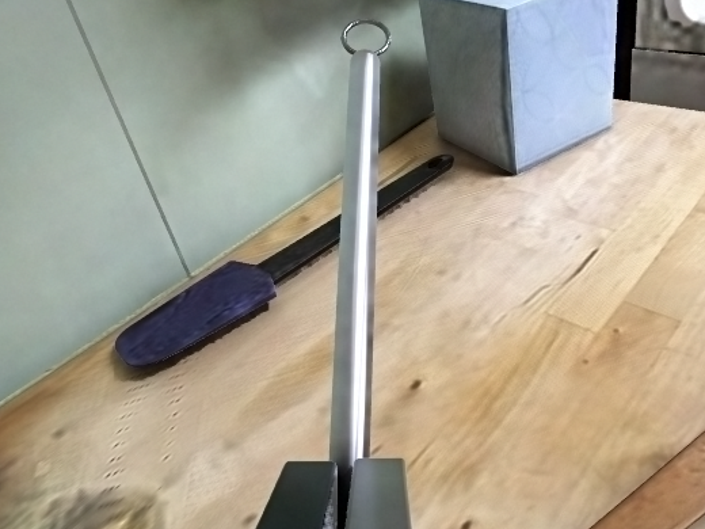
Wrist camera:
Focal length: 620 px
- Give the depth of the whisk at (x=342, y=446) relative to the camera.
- 9.0 cm.
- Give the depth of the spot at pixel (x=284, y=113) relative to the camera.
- 49.4 cm.
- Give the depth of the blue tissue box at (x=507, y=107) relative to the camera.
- 45.8 cm.
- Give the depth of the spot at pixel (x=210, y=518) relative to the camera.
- 30.7 cm.
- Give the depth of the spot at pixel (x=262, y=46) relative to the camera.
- 45.8 cm.
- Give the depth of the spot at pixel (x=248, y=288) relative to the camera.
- 42.4 cm.
